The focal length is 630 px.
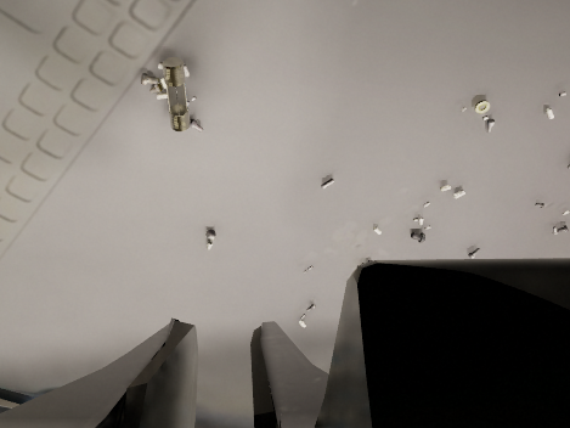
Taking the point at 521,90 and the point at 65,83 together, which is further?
the point at 521,90

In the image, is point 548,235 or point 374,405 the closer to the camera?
point 374,405

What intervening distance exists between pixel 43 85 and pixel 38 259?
0.199 feet

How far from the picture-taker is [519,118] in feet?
0.595

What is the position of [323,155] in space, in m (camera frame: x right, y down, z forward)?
(0.011, -0.017, 0.180)

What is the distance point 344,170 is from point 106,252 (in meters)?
0.077

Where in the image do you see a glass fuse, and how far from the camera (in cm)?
[180, 111], 15.6 cm

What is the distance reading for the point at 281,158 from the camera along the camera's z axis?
0.587 ft

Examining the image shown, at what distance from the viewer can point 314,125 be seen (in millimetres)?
173

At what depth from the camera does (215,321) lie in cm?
22.1

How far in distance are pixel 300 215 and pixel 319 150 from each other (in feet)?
0.081

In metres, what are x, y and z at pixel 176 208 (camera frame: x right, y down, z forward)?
(-0.032, -0.002, 0.185)

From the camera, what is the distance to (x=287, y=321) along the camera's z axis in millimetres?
227

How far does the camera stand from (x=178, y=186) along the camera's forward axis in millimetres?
180

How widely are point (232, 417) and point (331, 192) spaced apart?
4.77 inches

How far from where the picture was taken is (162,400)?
0.086m

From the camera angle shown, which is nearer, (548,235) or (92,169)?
(92,169)

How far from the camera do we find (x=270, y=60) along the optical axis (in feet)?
0.517
